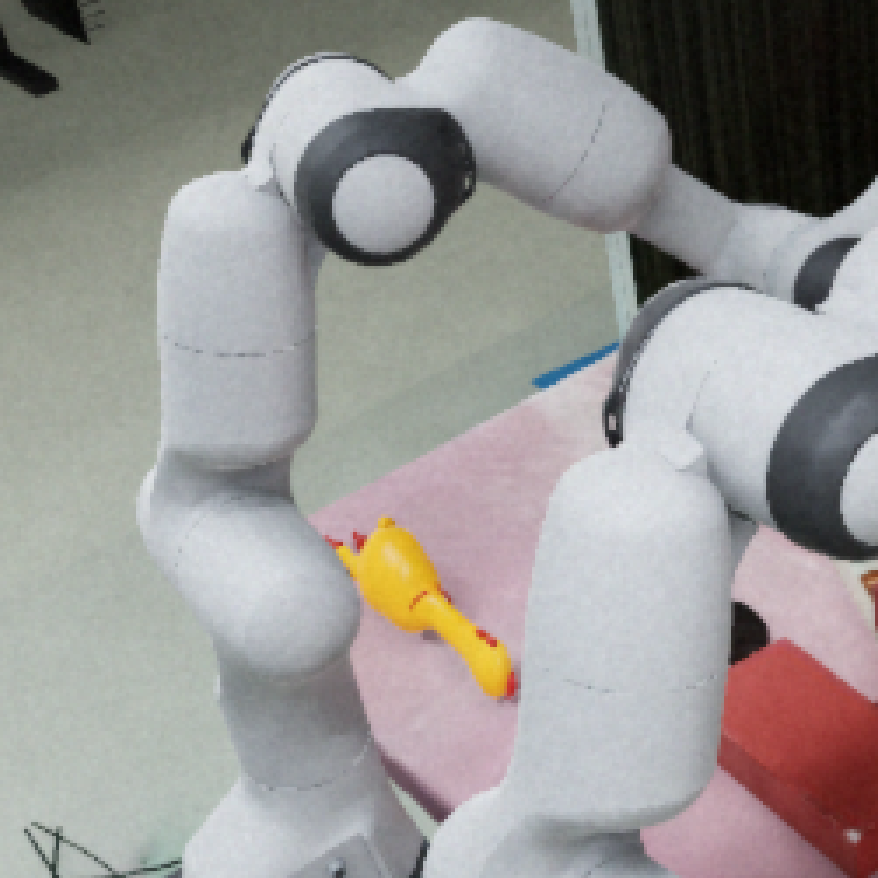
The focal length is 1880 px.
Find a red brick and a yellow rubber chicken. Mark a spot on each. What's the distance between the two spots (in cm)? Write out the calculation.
Red brick: pixel (837, 743), depth ≈ 159.6 cm
Yellow rubber chicken: pixel (421, 599), depth ≈ 183.9 cm
Offset across the image ≈ 40.0 cm
Depth offset = 183.9 − 159.6 = 24.3 cm
Straight-line distance = √(offset across the image² + depth offset²) = √(40.0² + 24.3²) = 46.8 cm
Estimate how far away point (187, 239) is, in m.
1.267
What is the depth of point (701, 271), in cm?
153.0
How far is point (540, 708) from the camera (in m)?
0.985
